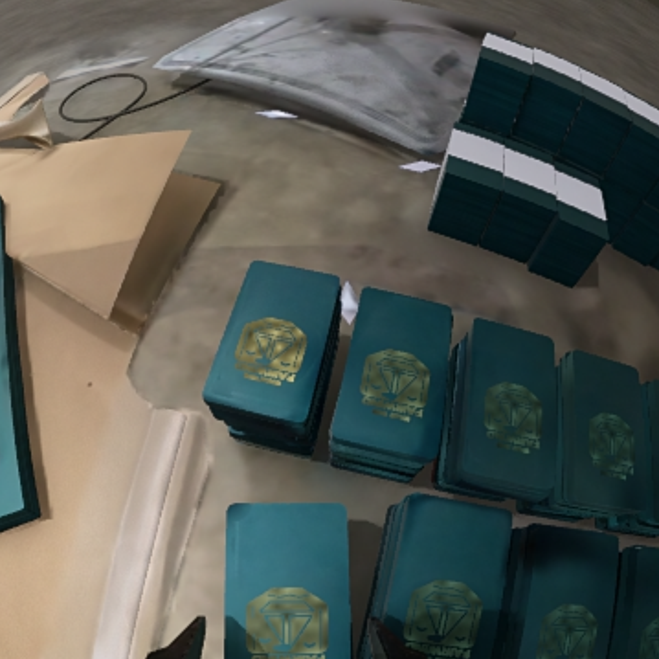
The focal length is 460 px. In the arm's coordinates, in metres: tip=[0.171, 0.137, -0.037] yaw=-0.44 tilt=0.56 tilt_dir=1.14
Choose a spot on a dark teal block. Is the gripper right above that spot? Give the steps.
Dark teal block: pixel (553, 87)
Where the gripper would land: (287, 617)
Gap right in the image ≈ 0.215 m
Gap up in the image ≈ 0.349 m
Image right, in the arm's axes = (cos(yaw), sin(yaw)) = (cos(-0.44), sin(-0.44)) = (0.905, -0.426)
Image up, in the arm's axes = (-sin(yaw), cos(yaw)) = (0.426, 0.905)
Move = gap right · image right + gap up · image up = 0.215 · (0.905, -0.426) + 0.349 · (0.426, 0.905) = (0.343, 0.224) m
Goal = tip + move = (0.171, 0.137) + (0.343, 0.224) = (0.514, 0.361) m
Distance to move = √(0.343² + 0.224²) = 0.410 m
Lined up (within 0.02 m)? 0.410 ≥ 0.02, so no
